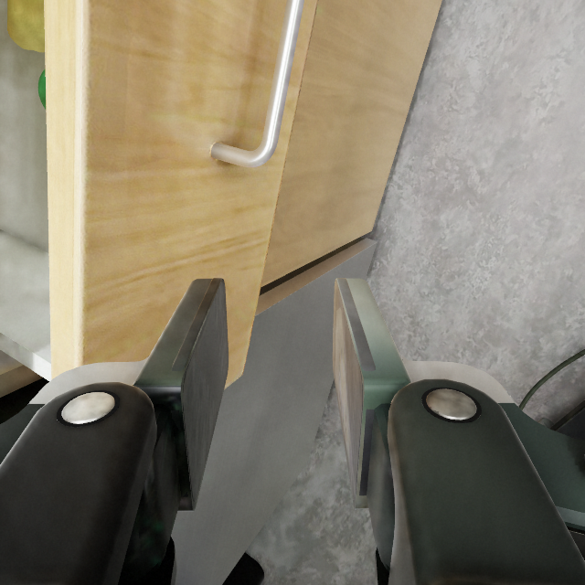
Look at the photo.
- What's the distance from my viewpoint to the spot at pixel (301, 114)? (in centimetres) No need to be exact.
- About 44 cm from the camera.
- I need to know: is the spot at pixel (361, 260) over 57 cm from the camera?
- yes
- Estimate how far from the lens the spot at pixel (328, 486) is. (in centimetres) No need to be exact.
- Looks like 123 cm.
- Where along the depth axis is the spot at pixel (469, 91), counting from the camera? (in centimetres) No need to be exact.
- Estimated at 81 cm.
